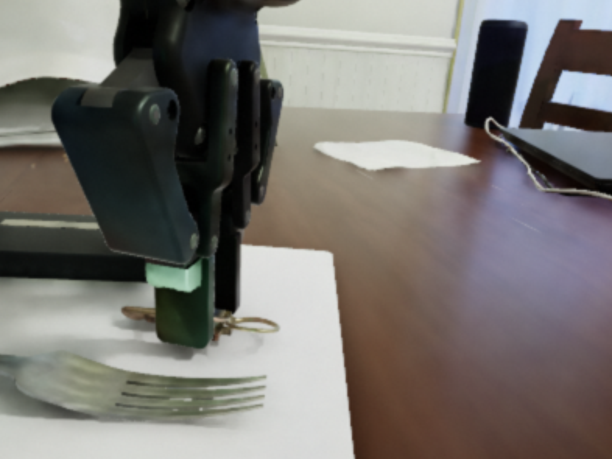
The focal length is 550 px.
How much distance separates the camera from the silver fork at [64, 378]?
0.183 m.
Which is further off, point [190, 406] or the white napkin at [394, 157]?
The white napkin at [394, 157].
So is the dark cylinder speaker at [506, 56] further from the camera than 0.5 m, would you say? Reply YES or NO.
YES.
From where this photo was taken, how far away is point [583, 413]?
0.214 m.
